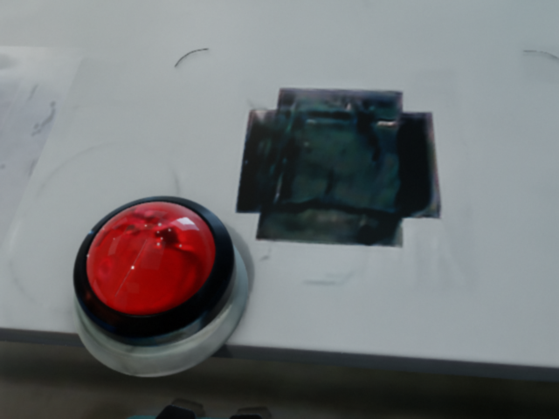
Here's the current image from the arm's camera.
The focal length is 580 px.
What is the depth value of the red button near x=188, y=283? No need to be exact. 34 centimeters
Along the viewing direction, how far away is point x=169, y=399? No need to be exact. 109 centimeters
i need the depth for point x=448, y=373
No need to be exact. 38 centimeters
I'd like the distance from the camera to point x=173, y=251. No need to be exact. 34 centimeters
For point x=353, y=238 and point x=304, y=413, which is farther from the camera? point x=304, y=413
From the camera, how far is point x=3, y=125? No need to be exact. 49 centimeters
Tell me the distance from the camera to point x=28, y=368. No need to be exact. 113 centimeters
Please determine how far apart point x=3, y=125 and point x=448, y=373 are. No need to be exact. 40 centimeters
